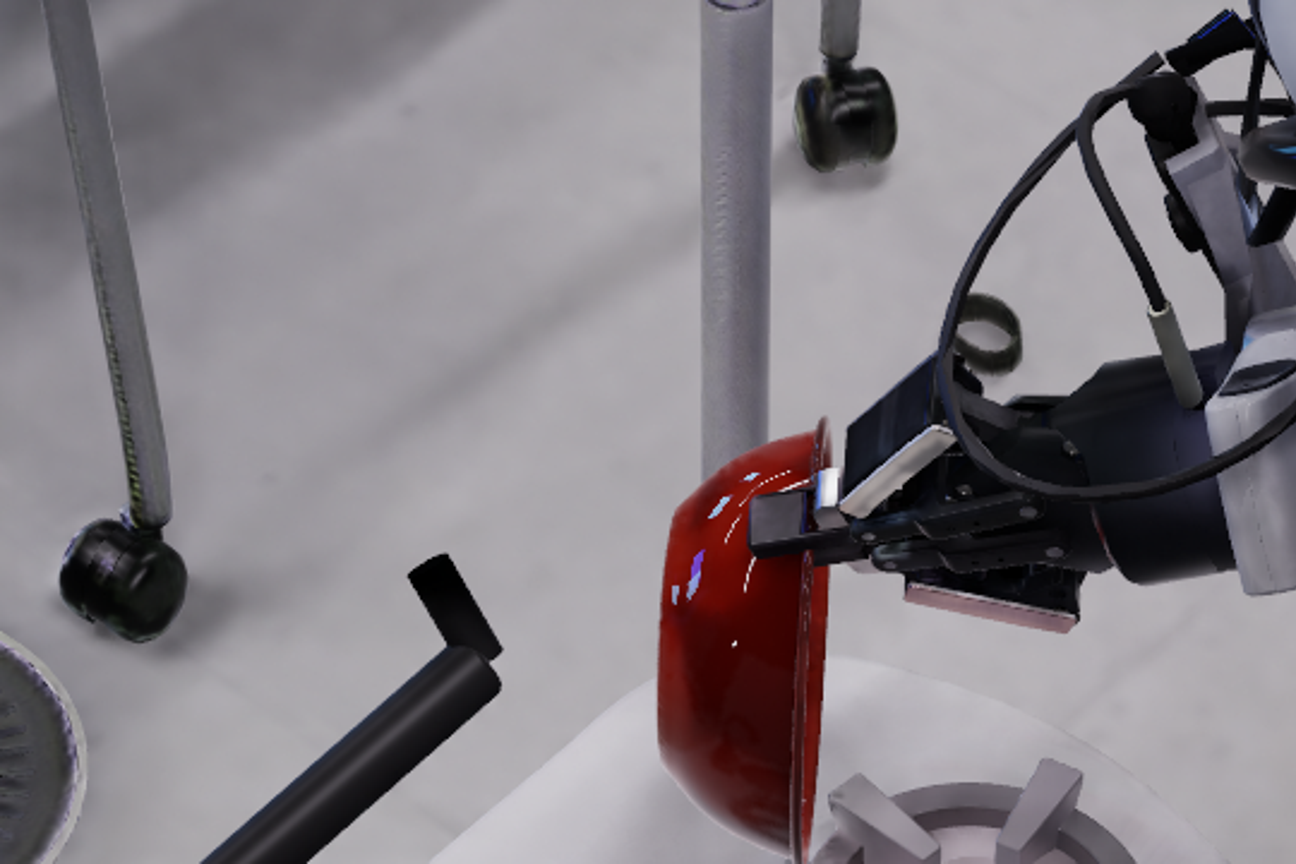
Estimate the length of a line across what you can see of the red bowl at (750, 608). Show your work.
Physical size ≈ 13.2 cm
Opposite edges: (732, 834), (751, 449)
Size in pixels = √((751 − 732)² + (834 − 449)²) = 385 px
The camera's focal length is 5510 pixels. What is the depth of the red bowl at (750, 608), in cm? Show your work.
Distance from the camera = focal length × physical size ÷ size in pixels = 5510 × 13.2 ÷ 385 = 188.9 cm
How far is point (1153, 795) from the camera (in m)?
2.075
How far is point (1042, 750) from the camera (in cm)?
209.1
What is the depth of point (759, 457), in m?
1.884
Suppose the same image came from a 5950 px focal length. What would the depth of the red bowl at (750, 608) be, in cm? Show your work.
Distance from the camera = focal length × physical size ÷ size in pixels = 5950 × 13.2 ÷ 385 = 204.0 cm
